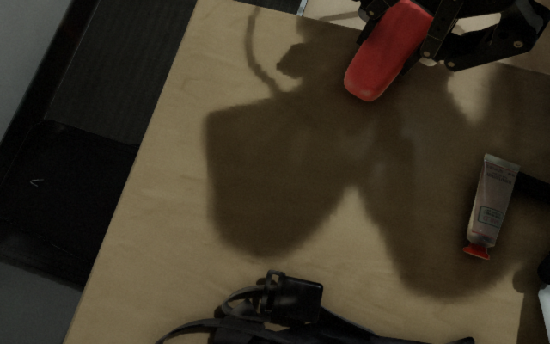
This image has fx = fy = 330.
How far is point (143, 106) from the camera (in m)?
1.130
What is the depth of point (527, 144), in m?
0.286
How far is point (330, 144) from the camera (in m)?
0.289
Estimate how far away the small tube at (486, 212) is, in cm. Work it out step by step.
Actual size ≈ 7.3 cm
Opposite edges: (476, 244), (503, 159)
Size in the image = √((503 − 476)² + (244 − 159)²) = 89 px
Distance from the camera = focal length × actual size / size in the image = 330 × 7.3 / 89 = 27.1 cm
